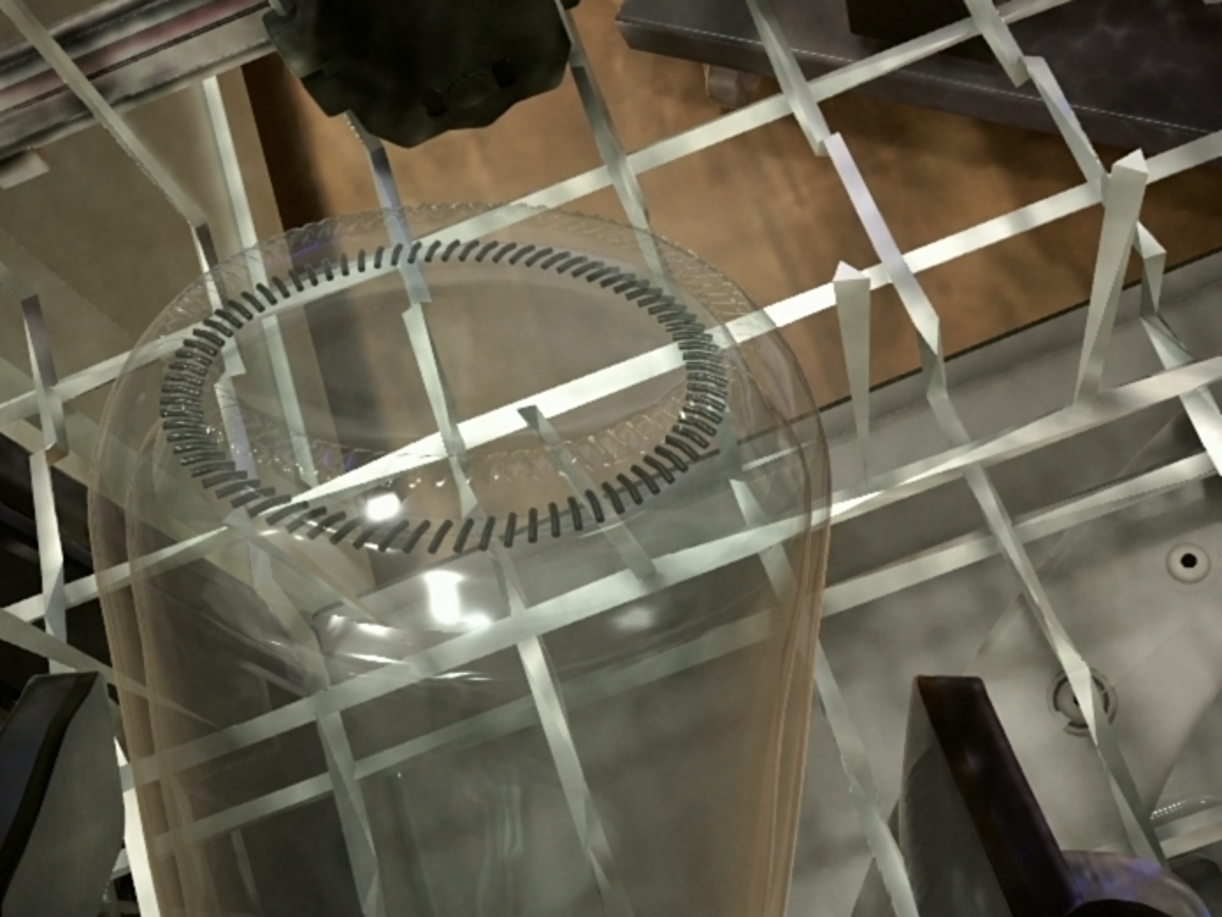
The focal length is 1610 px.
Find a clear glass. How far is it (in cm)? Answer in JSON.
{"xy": [374, 650], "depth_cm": 13.5}
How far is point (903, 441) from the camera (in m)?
0.683
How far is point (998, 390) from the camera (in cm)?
67.9
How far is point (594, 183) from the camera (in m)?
0.335
